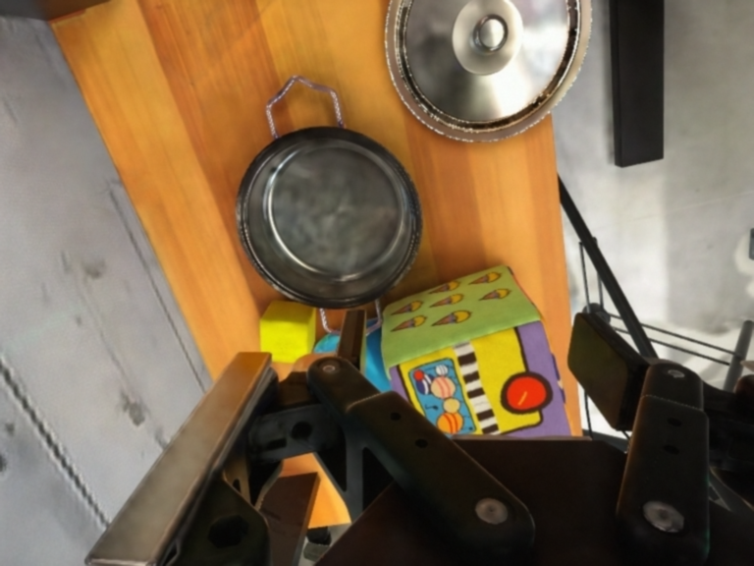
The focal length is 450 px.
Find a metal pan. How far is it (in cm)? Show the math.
Location: (304, 185)
Edge pixels: (263, 148), (398, 283)
Span in the image = √((398 - 263)² + (283 - 148)²) = 191 px
Real span ≈ 10.1 cm
Distance = focal length × real span / span in the image = 450 × 10.1 / 191 = 23.8 cm
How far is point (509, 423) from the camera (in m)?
0.224
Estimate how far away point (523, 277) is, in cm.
27.9
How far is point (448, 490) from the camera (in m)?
0.071
